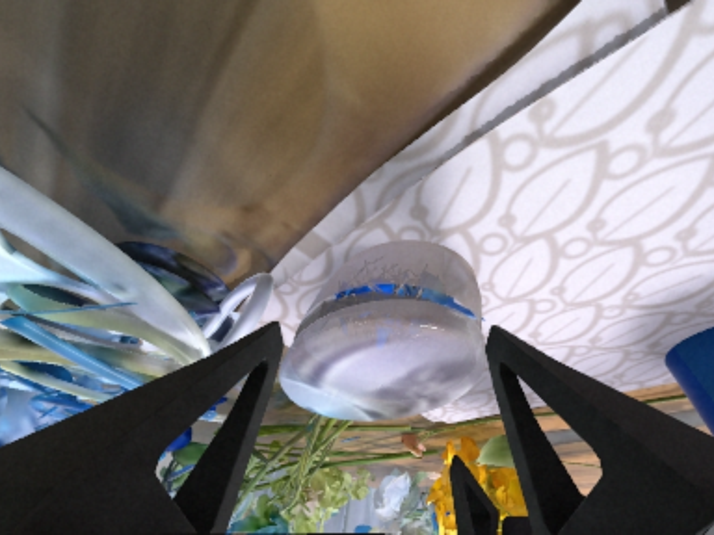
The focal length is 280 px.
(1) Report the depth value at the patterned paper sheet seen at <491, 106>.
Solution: 0.094 m
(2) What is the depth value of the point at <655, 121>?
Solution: 0.081 m
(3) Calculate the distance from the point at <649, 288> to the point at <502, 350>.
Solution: 0.113 m
